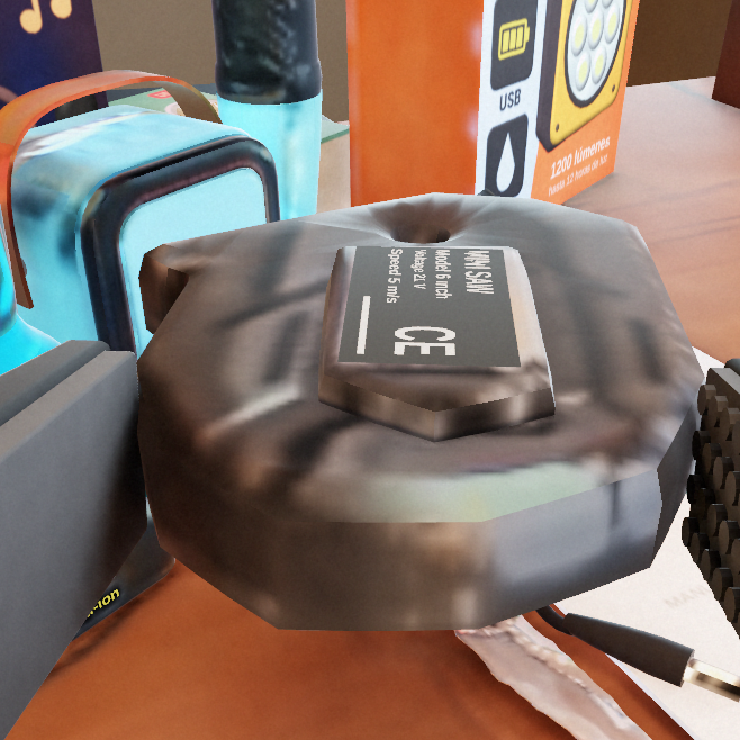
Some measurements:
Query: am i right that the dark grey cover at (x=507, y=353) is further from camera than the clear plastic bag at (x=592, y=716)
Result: No
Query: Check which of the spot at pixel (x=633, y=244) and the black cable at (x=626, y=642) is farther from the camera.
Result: The black cable at (x=626, y=642)
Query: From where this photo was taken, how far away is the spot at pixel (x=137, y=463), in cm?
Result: 10.4 centimeters
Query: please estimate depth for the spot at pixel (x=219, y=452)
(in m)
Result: 0.091 meters
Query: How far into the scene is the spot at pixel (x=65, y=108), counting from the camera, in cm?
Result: 39.7 centimeters
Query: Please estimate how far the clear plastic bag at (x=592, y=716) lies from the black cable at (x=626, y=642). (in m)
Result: 0.019 meters
